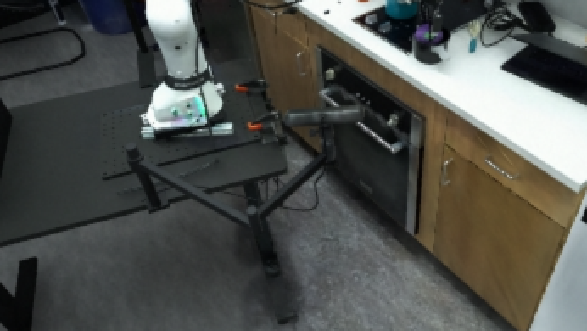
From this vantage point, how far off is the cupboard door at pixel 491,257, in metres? 1.71 metres
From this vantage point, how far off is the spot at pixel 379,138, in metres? 1.85 metres
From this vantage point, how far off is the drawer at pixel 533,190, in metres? 1.39 metres
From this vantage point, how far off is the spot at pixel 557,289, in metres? 1.22 metres
